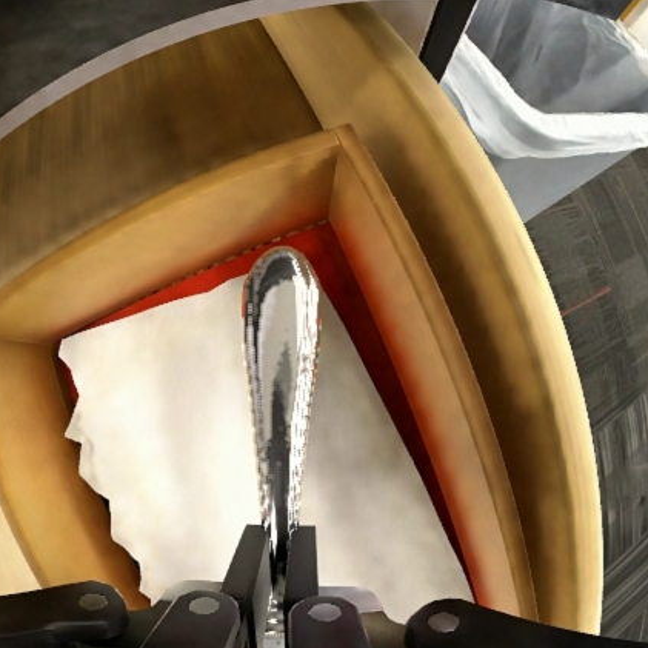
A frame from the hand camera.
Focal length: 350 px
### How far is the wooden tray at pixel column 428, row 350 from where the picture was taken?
approx. 9.3 cm

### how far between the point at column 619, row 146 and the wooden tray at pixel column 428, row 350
approx. 30.8 cm

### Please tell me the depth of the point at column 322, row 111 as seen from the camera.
approx. 14.7 cm

